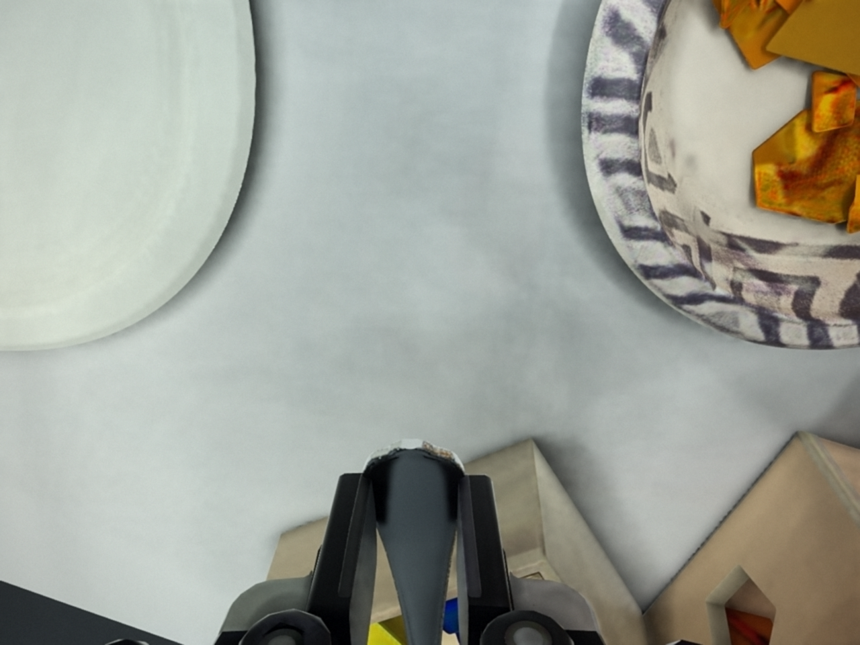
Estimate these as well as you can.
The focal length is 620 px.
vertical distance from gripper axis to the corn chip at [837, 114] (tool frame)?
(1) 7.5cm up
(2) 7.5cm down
(1) 7.5cm up
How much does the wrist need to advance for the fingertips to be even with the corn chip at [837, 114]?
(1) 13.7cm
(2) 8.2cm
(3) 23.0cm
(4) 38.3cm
(2) 8.2cm
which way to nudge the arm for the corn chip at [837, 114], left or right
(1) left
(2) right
(2) right
